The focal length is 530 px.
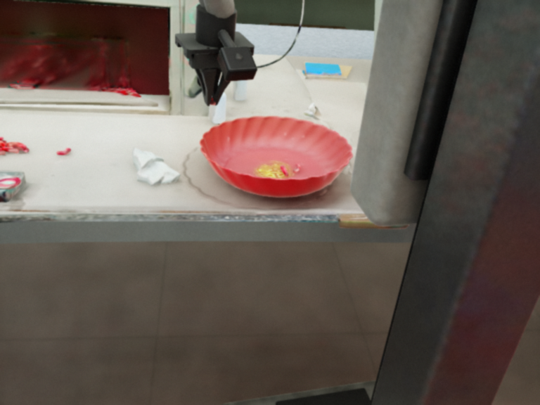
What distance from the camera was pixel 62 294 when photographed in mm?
1625

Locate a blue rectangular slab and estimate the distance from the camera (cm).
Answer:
(330,70), 137.8 cm

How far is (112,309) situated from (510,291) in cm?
128.8

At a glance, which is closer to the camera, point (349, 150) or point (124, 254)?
point (349, 150)

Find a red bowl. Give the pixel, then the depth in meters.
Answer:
[268,143], 0.979 meters

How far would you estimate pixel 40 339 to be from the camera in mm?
1469

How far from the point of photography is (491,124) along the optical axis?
460 mm

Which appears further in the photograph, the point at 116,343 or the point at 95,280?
the point at 95,280

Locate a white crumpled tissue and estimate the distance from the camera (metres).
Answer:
[152, 171], 0.840 metres

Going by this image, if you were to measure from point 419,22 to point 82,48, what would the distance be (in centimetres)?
78.0

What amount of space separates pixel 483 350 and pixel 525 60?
31.9 centimetres

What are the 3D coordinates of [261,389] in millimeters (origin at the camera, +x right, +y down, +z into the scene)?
(-21, 484, 1381)

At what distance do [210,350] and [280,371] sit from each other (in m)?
0.202

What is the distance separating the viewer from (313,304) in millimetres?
1676

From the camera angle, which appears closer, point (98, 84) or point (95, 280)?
point (98, 84)

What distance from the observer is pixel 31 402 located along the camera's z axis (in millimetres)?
1297

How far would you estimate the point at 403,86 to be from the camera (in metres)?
0.549

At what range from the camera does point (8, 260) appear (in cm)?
174.3

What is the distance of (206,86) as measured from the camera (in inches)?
31.08

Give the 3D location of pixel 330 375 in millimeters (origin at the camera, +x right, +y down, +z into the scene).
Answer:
(164, 465, 1440)
